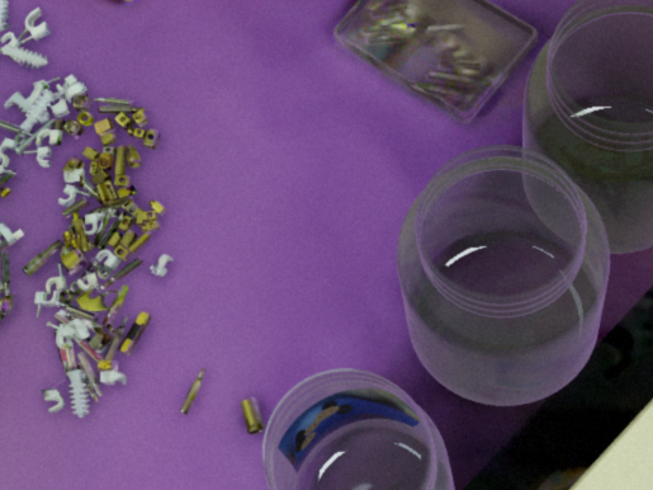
Q: Any idea how far the spot at pixel (497, 17) is from the spot at pixel (103, 362)?
(A) 26.5 inches
(B) 117.1 inches
(C) 12.6 inches
(D) 55.7 inches
A: C
Q: From the camera, how far is the clear jar near (505, 215)?
(A) 32.4 inches
(B) 68.9 inches
(C) 15.2 inches
(D) 146.7 inches
A: A
Q: What is the depth value of the spot at pixel (20, 105)?
(A) 25.7 inches
(B) 36.1 inches
A: B
